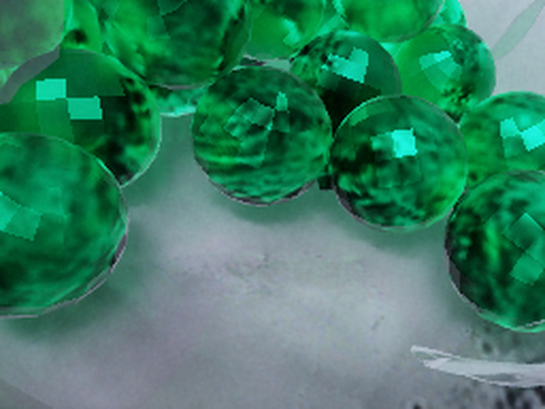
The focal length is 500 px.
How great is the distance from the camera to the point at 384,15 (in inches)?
7.70

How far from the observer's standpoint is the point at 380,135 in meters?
0.156

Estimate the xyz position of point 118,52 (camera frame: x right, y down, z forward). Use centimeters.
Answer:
(-4.8, -5.0, 17.5)

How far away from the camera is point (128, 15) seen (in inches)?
6.37

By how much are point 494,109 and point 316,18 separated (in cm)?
8.5

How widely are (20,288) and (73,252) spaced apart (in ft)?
0.046

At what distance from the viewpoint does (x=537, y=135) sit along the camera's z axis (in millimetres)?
158

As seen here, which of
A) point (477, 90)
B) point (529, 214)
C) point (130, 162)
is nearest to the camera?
point (529, 214)

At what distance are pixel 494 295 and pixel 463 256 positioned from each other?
14 millimetres

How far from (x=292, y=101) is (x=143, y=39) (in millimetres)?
49

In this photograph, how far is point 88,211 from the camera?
0.461ft

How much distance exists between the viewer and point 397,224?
16.5 cm

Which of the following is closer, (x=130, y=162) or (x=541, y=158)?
(x=541, y=158)

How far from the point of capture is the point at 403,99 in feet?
0.538

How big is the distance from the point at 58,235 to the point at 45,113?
51 millimetres

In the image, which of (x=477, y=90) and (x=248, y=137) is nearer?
(x=248, y=137)

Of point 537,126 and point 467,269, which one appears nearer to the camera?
point 467,269

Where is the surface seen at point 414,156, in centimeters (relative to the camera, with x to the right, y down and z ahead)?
(4.5, -1.5, 15.2)

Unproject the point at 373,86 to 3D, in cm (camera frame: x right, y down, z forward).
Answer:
(4.1, -4.7, 19.2)

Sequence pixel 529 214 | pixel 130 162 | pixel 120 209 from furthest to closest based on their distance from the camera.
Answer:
1. pixel 130 162
2. pixel 120 209
3. pixel 529 214

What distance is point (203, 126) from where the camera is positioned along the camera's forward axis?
0.172 meters

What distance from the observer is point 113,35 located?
16.9 centimetres

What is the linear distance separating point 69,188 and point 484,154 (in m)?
0.130
